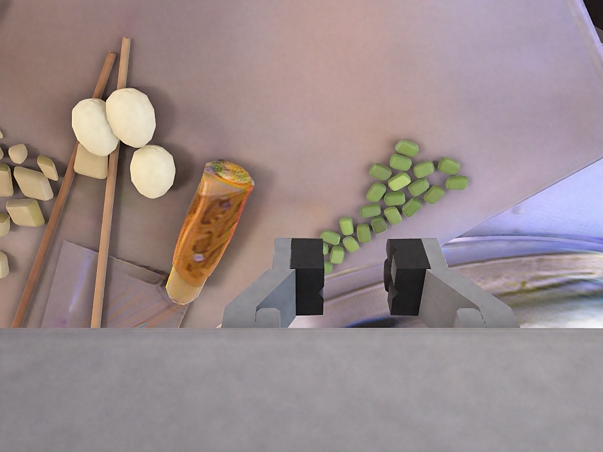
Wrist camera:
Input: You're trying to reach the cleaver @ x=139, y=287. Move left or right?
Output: Left
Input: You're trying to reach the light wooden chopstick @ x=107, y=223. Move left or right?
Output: Left
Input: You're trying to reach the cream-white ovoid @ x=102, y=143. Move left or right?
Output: Left
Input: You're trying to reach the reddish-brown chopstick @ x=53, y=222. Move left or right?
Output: Left
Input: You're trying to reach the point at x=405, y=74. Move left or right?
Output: Right
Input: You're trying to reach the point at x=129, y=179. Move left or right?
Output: Left
